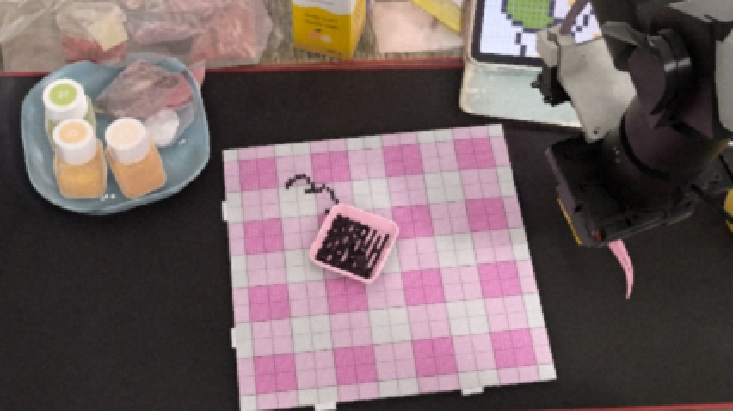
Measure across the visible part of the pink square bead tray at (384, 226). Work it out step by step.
True size ≈ 5.1 cm
Edges: (321, 227), (386, 257)
Size in pixels = √((386 − 321)² + (257 − 227)²) = 72 px
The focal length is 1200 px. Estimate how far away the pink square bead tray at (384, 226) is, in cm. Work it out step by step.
Depth = focal length × true size ÷ size in pixels = 1200 × 5.1 ÷ 72 = 85.0 cm
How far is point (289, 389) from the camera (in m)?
0.80
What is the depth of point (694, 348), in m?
0.81
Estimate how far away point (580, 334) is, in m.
0.82
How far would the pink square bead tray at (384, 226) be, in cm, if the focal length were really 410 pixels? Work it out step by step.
Depth = focal length × true size ÷ size in pixels = 410 × 5.1 ÷ 72 = 29.0 cm
